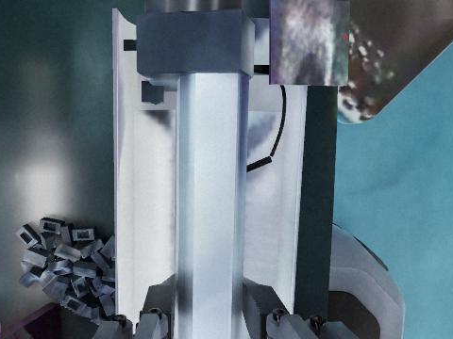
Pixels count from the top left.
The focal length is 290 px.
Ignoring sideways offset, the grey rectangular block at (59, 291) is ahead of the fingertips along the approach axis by 7 cm.
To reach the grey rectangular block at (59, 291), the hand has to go left.
